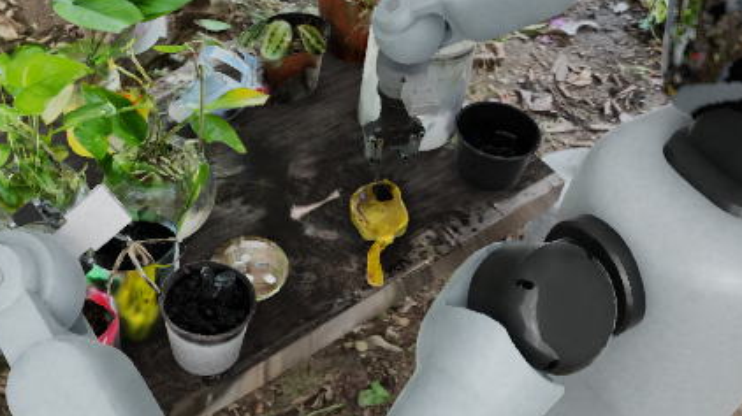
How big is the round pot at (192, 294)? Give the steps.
Actual span ~ 14.2 cm
Opposite edges: (183, 368), (221, 263)
Span in the image = sqrt((221 - 183)**2 + (368 - 263)**2) = 112 px
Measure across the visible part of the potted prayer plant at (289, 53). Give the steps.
Actual span ~ 16.1 cm
Opposite edges: (274, 16), (307, 96)
Span in the image = sqrt((307 - 274)**2 + (96 - 16)**2) = 87 px
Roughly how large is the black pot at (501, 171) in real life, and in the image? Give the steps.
Actual span ~ 15.4 cm
Opposite edges: (497, 101), (497, 191)
Span in the image = 191 - 101 = 90 px
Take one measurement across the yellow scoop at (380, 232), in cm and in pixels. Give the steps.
Actual span ~ 6.8 cm
Opposite edges: (364, 237), (407, 226)
Span in the image = sqrt((407 - 364)**2 + (237 - 226)**2) = 44 px
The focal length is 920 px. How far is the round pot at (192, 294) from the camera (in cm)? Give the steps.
Distance from the camera = focal length * actual span / span in the image = 920 * 14.2 / 112 = 116.6 cm
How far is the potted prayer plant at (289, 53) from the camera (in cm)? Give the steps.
Distance from the camera = focal length * actual span / span in the image = 920 * 16.1 / 87 = 170.3 cm
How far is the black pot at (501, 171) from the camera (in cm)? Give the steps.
Distance from the camera = focal length * actual span / span in the image = 920 * 15.4 / 90 = 157.4 cm
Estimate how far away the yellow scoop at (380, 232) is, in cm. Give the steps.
Distance from the camera = focal length * actual span / span in the image = 920 * 6.8 / 44 = 142.2 cm
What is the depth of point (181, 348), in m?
1.160
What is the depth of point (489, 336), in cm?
67.7
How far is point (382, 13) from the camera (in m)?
1.226
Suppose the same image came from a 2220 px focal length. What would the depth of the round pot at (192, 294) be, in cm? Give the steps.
Distance from the camera = focal length * actual span / span in the image = 2220 * 14.2 / 112 = 281.5 cm
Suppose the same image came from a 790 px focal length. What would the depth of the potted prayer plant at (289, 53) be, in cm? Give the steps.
Distance from the camera = focal length * actual span / span in the image = 790 * 16.1 / 87 = 146.2 cm
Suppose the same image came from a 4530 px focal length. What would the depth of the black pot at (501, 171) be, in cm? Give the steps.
Distance from the camera = focal length * actual span / span in the image = 4530 * 15.4 / 90 = 775.1 cm
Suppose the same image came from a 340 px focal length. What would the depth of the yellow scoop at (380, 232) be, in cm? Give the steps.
Distance from the camera = focal length * actual span / span in the image = 340 * 6.8 / 44 = 52.5 cm
